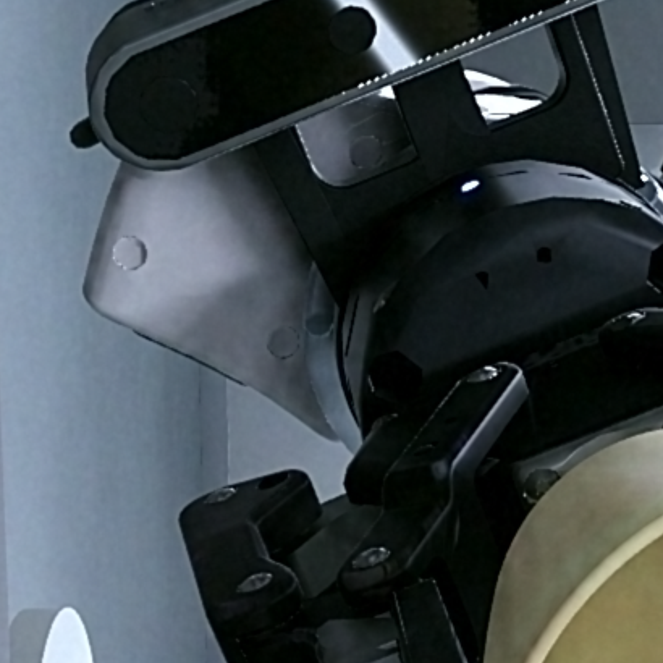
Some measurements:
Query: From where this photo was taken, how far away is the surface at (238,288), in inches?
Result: It's 16.0 inches away.
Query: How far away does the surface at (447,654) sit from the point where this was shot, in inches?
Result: Depth: 9.6 inches.
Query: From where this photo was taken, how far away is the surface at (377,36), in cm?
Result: The surface at (377,36) sits about 35.4 centimeters away.
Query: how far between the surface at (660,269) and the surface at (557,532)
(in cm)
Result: My estimate is 15.4 centimeters.
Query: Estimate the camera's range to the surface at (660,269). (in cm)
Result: About 36.6 centimeters from the camera.
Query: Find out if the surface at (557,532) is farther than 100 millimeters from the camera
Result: yes
